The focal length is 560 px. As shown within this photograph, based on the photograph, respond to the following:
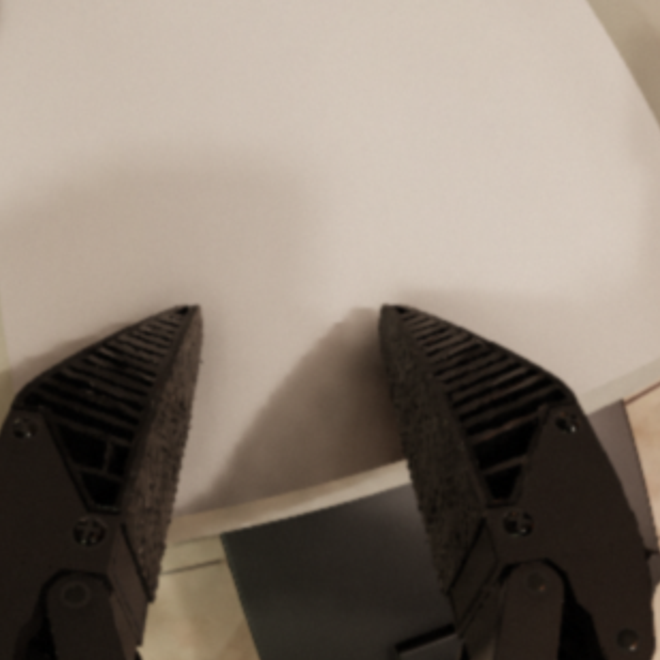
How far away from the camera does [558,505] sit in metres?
0.08

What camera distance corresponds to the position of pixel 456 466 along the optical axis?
0.09 m

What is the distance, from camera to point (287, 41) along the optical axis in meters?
0.15

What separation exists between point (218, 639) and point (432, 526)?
3.253 feet

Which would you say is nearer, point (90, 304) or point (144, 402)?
point (144, 402)

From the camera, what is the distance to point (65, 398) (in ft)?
0.31

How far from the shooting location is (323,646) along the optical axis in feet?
2.13

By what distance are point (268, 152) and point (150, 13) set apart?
2.55 inches

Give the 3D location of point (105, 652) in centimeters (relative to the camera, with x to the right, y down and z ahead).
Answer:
(-2.5, 4.0, 5.6)

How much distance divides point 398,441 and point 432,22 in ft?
0.42

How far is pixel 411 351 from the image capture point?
112mm

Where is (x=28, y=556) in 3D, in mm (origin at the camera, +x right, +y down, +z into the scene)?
(-39, 32, 64)

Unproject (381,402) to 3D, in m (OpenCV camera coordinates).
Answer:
(0.013, 0.018, 0.140)

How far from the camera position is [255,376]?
0.453ft

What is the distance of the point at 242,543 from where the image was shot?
66.1 cm

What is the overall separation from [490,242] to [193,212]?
0.08 m

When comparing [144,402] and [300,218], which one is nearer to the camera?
[144,402]

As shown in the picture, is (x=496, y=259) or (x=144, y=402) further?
(x=496, y=259)

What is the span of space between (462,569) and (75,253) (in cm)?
11.9

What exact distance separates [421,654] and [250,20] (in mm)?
714

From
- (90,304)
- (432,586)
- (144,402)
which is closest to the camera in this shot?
(144,402)

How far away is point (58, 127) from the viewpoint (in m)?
0.14

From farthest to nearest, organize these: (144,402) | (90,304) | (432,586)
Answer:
(432,586) > (90,304) > (144,402)
